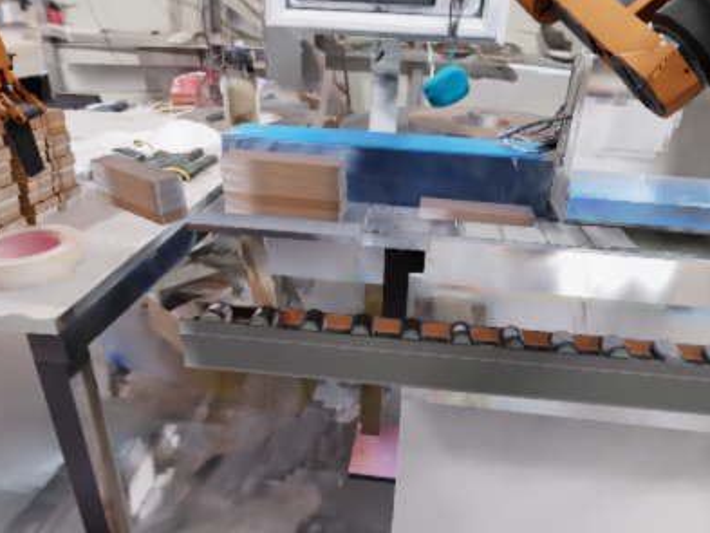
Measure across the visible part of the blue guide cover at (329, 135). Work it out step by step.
True size ≈ 47.6 cm
Edge pixels: (229, 129), (511, 148)
Size in pixels = sqrt((511 - 229)^2 + (148 - 129)^2) = 283 px
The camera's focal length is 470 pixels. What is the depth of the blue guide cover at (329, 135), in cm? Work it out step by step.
Distance = focal length * true size / size in pixels = 470 * 47.6 / 283 = 79.1 cm
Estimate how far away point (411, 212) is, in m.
0.74
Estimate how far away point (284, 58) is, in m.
2.26
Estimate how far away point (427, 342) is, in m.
0.45
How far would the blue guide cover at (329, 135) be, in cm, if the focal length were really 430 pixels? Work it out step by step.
Distance = focal length * true size / size in pixels = 430 * 47.6 / 283 = 72.3 cm
